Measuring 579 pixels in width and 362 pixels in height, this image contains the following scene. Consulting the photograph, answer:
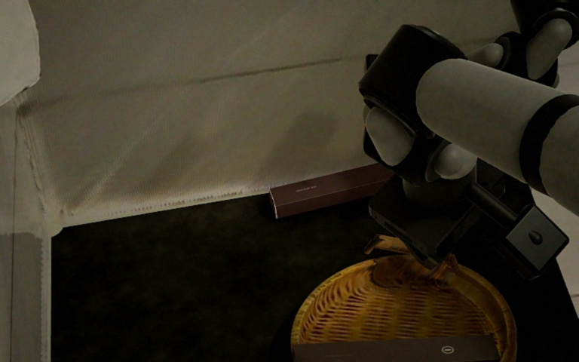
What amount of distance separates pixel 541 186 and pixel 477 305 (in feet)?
2.071

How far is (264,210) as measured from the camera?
5.728ft

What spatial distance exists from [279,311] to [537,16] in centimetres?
38.9

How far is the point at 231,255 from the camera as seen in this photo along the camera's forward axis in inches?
66.85

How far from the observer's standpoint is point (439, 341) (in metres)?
1.541

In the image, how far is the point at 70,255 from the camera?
5.645 ft

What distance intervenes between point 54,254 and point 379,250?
0.344 metres

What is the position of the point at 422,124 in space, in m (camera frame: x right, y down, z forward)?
(0.090, -0.038, 1.098)

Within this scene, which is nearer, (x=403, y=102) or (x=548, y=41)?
(x=403, y=102)

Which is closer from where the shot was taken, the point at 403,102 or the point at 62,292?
the point at 403,102

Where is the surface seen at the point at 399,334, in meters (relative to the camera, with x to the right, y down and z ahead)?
(0.107, 0.149, 1.582)

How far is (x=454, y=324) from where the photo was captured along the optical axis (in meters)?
1.585

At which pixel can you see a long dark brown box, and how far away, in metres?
[358, 185], 1.732 metres

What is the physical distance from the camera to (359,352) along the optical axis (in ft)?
5.000

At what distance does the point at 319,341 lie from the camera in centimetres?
158.5

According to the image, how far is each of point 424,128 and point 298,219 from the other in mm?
639

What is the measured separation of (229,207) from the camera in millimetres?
1755

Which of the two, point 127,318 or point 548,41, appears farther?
point 127,318
